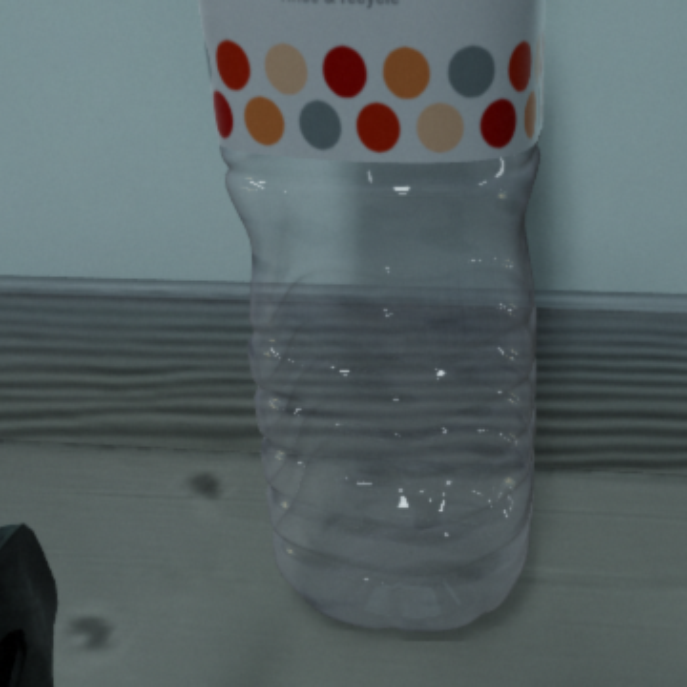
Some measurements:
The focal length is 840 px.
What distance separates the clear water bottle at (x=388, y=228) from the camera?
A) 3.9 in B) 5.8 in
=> B
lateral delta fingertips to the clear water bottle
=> 0.3 in left
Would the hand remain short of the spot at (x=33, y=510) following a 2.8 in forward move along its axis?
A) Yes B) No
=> A
